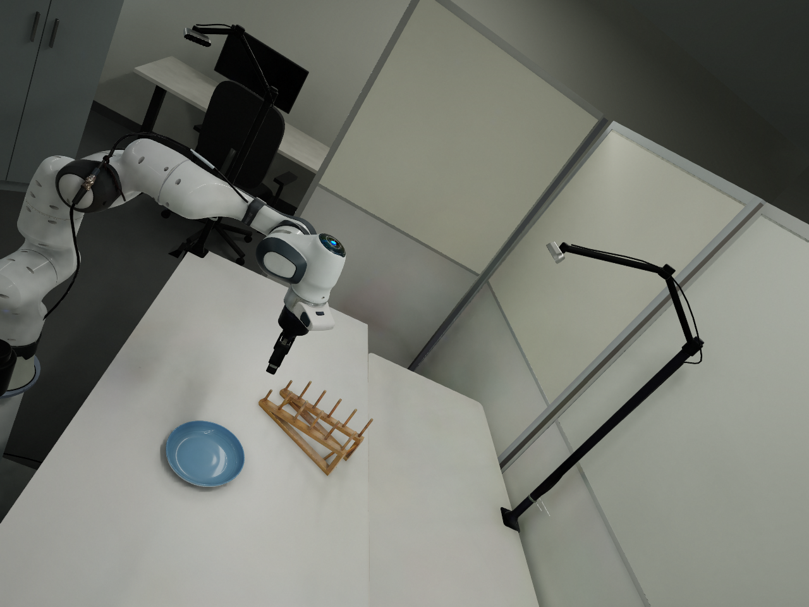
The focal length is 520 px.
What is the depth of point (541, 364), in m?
2.09
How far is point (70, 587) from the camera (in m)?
0.95
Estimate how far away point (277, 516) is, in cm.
130.9
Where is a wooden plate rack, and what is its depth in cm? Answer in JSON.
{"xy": [318, 435], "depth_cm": 150.1}
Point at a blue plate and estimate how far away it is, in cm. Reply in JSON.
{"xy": [204, 451], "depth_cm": 133.3}
